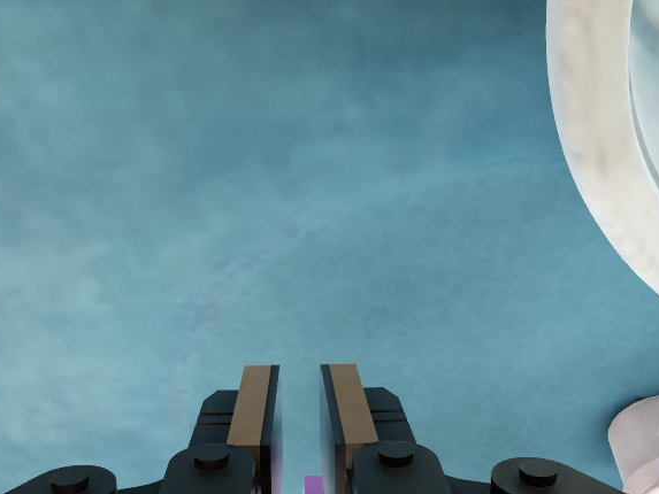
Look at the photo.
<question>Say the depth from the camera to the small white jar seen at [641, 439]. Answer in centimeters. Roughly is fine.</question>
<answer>38cm</answer>
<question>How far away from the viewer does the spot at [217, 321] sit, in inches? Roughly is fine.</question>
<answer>14in</answer>
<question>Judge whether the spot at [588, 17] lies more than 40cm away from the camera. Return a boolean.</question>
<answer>false</answer>
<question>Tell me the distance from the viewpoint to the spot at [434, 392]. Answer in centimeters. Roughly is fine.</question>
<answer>39cm</answer>
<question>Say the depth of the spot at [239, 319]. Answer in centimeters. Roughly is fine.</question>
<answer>35cm</answer>
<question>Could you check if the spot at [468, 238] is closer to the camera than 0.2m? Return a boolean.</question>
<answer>false</answer>
